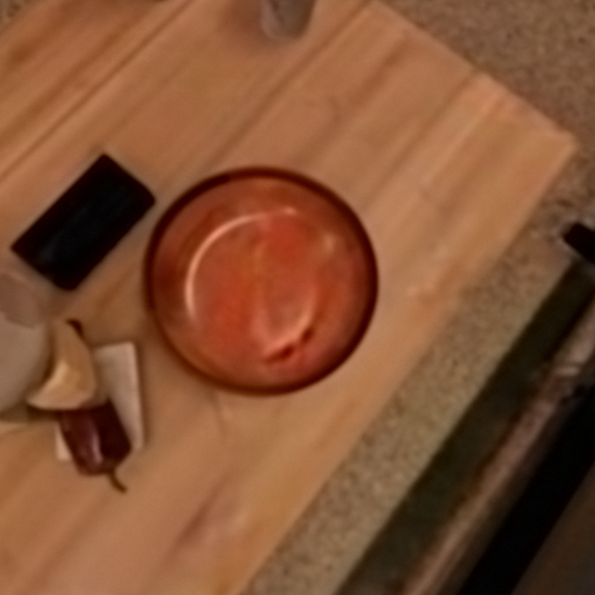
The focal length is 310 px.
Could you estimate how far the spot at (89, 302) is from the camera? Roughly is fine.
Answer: 0.28 m
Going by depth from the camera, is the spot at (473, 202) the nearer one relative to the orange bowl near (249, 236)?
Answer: no
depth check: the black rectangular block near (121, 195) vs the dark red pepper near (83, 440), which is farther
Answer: the black rectangular block
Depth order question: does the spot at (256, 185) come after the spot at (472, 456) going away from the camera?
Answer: no
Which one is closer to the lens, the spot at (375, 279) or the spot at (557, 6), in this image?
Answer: the spot at (375, 279)
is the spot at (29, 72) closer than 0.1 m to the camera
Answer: no
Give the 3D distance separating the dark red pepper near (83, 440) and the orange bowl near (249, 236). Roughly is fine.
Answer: 0.23 m
